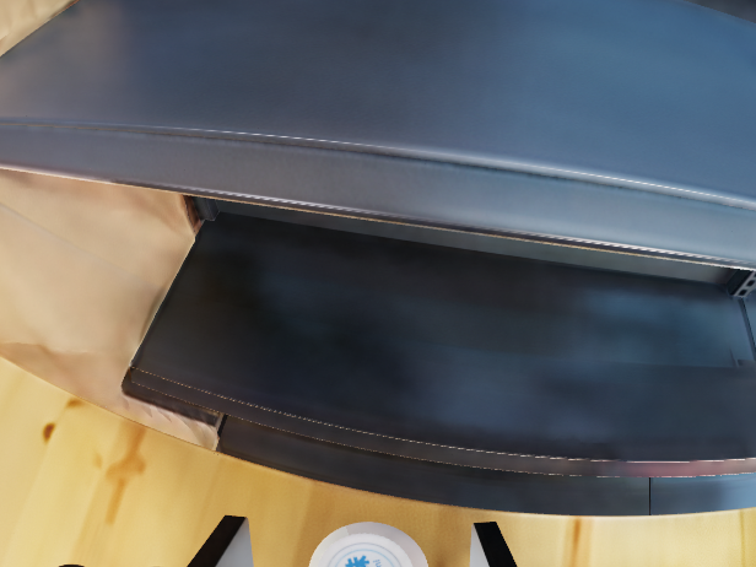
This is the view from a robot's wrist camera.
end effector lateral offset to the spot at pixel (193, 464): 13.1 centimetres left.
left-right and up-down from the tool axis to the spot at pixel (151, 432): 17.0 centimetres left, 4.1 centimetres down.
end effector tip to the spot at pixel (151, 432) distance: 25.6 centimetres.
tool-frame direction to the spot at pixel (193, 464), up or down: Down.
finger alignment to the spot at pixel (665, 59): 19.0 centimetres right, 21.8 centimetres up.
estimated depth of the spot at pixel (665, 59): 25.9 centimetres.
